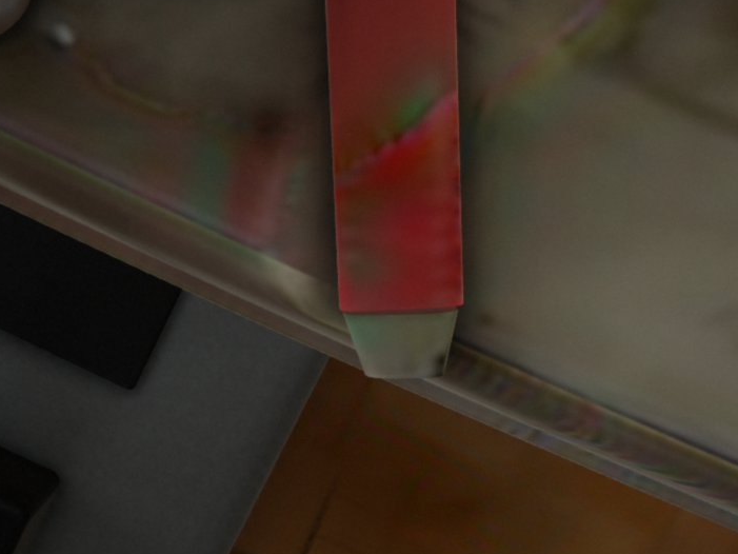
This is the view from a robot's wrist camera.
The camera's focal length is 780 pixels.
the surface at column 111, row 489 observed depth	65 cm
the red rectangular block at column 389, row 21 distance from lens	15 cm
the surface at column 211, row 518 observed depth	66 cm
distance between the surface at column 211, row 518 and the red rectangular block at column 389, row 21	59 cm
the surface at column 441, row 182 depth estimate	15 cm
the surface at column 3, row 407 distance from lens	64 cm
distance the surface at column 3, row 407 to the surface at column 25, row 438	3 cm
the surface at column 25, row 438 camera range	64 cm
